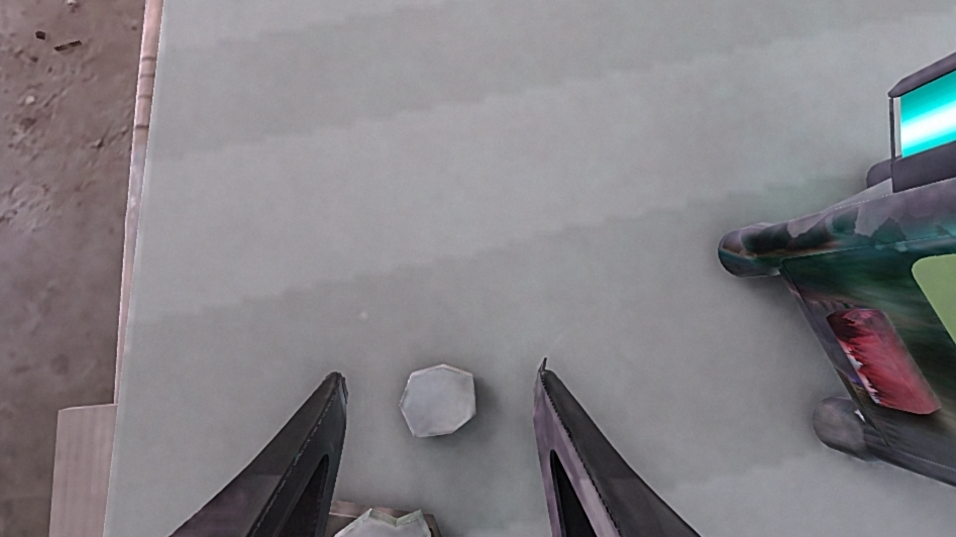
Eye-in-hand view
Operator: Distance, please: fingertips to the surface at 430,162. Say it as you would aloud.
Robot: Eight centimetres.
